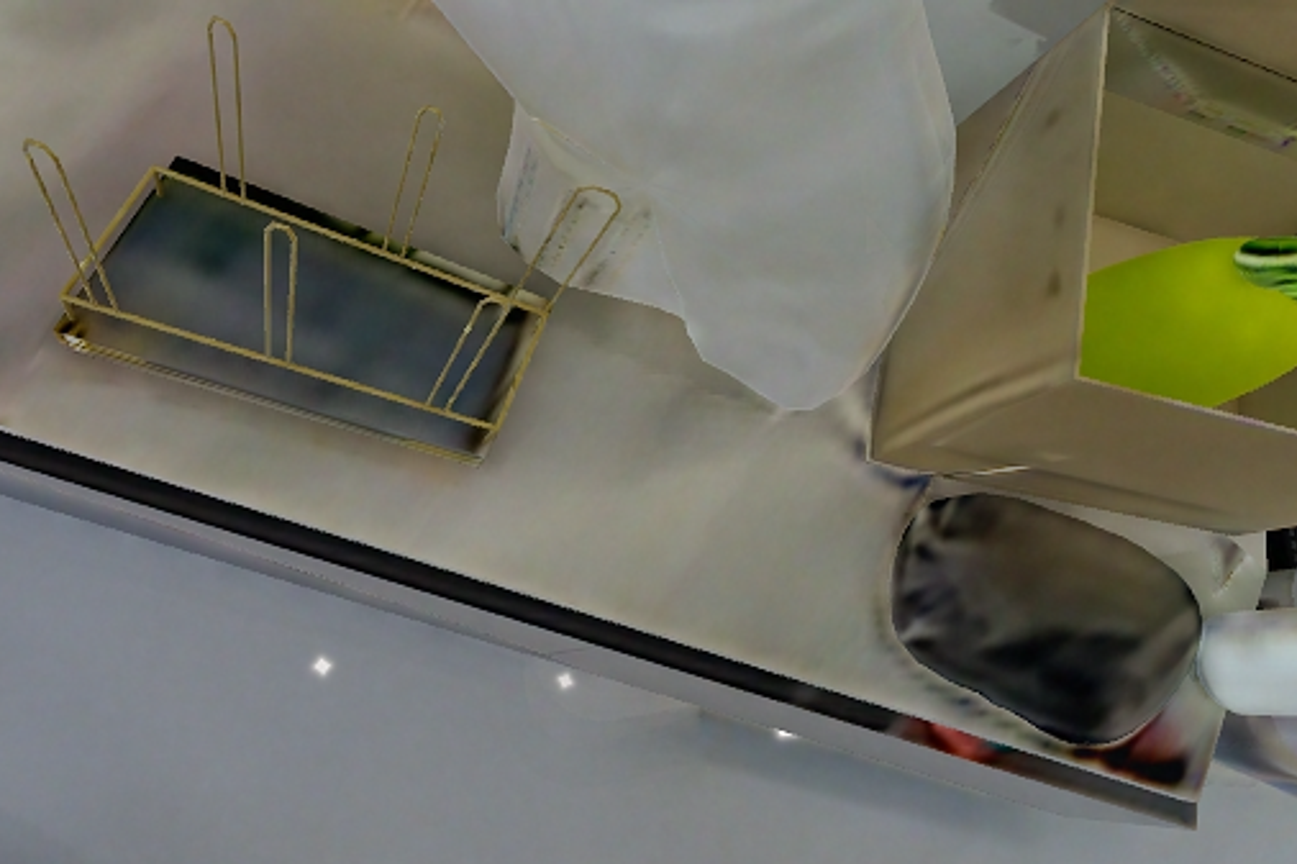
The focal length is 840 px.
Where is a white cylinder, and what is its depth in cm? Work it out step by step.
Position in the image: (1241, 657)
Endpoints: (1279, 608), (1279, 715)
Size in pixels = 715 − 608 = 107 px
Actual size ≈ 7.2 cm
Depth = focal length × actual size ÷ size in pixels = 840 × 7.2 ÷ 107 = 56.5 cm
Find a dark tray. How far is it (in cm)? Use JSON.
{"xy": [331, 337], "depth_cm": 45.0}
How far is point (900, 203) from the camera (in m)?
0.35
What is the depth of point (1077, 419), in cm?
46.3
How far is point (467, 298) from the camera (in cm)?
48.0
